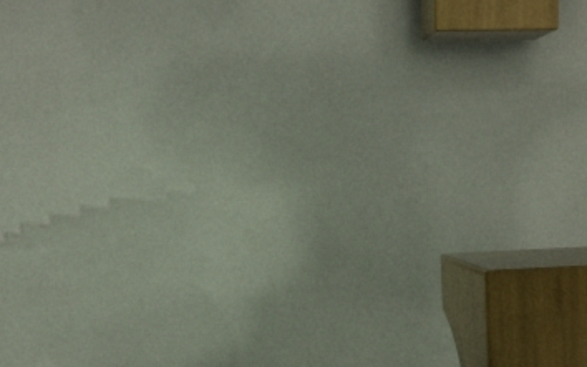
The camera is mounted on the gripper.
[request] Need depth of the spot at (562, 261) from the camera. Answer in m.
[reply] 0.116 meters.
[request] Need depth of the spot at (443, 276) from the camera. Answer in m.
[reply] 0.134 meters.
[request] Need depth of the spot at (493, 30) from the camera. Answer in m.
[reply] 0.185 meters.
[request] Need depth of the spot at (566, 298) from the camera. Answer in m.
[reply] 0.110 meters.
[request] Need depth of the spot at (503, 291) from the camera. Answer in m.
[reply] 0.109 meters.
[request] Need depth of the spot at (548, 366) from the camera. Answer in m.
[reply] 0.110 meters.
